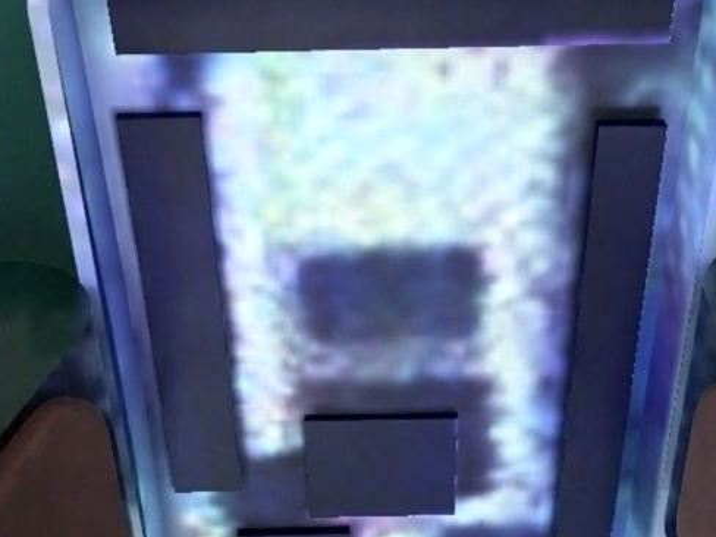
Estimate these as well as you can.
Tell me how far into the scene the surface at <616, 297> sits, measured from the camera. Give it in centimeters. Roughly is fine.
13
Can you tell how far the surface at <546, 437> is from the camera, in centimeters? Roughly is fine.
14
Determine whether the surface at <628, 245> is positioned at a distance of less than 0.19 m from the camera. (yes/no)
yes
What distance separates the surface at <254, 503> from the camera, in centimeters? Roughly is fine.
15
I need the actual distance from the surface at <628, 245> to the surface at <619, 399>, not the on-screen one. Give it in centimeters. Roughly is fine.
2
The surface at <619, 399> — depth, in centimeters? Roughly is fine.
14
